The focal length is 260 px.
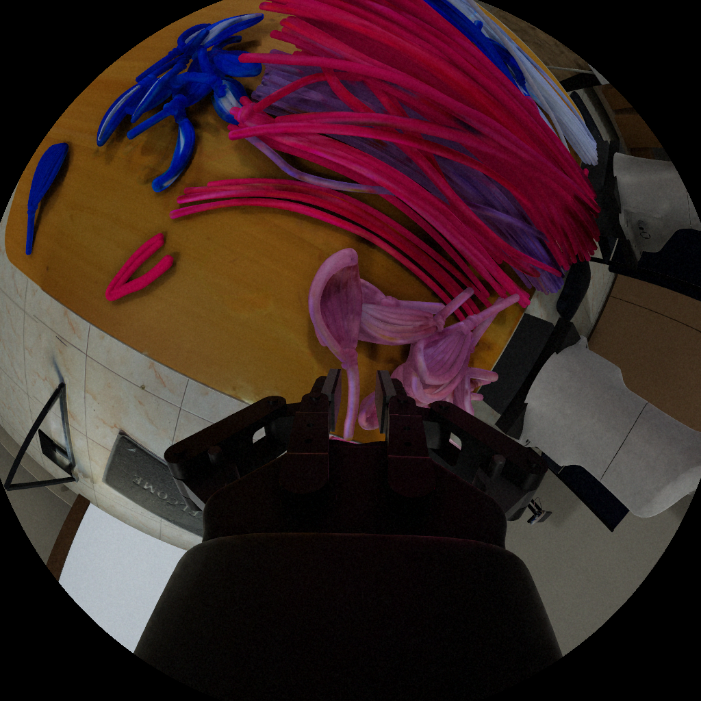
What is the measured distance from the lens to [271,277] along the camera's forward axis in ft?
0.562

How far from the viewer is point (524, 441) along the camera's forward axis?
0.292 metres

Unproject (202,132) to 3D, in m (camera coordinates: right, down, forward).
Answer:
(-0.107, -0.158, 0.116)

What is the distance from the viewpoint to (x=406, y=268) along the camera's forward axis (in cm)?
19.2

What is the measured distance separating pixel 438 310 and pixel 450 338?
24 millimetres

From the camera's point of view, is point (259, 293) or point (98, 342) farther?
point (98, 342)

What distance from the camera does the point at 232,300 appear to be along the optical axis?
0.558 ft

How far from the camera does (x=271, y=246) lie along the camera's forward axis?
0.536 feet

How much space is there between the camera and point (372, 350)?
210 millimetres

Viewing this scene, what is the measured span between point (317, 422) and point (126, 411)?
0.926 meters

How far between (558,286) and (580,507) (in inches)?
65.63

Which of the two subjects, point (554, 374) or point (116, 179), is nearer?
point (116, 179)

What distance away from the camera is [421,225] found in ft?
0.531

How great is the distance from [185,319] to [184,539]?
1.461m

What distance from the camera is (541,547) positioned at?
0.918 metres

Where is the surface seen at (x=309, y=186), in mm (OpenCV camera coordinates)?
(-28, -111, 149)

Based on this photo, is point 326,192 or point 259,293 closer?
point 326,192
